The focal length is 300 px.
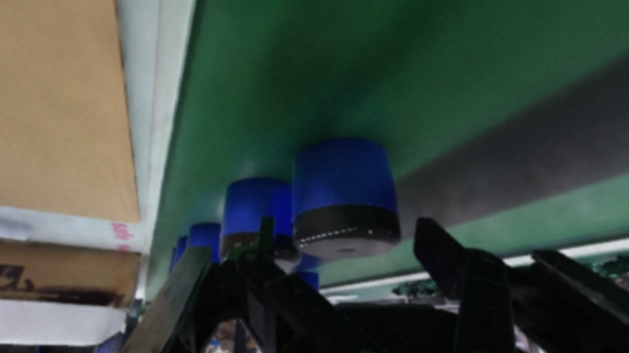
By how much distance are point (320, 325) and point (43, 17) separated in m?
0.112

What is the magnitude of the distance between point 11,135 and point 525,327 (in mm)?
226

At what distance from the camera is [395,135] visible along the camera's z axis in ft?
0.548

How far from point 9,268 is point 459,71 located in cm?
45.0

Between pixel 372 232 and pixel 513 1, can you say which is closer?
pixel 513 1

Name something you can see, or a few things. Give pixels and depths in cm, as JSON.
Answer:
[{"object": "blue speaker", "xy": [331, 217], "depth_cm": 14.7}]

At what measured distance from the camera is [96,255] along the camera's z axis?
1.124 feet

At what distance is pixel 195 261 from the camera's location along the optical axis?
0.325 ft

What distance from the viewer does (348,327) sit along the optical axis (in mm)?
77

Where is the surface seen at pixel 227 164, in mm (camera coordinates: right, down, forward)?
(-59, -8, 191)

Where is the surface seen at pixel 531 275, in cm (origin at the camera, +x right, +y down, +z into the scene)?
(7.5, 3.4, 11.8)

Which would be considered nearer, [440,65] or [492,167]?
[440,65]

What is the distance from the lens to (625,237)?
322 mm

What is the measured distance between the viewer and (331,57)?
0.381ft

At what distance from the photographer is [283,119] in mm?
150

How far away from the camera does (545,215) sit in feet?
0.955

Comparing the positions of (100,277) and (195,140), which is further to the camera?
(100,277)

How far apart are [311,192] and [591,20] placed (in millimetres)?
121
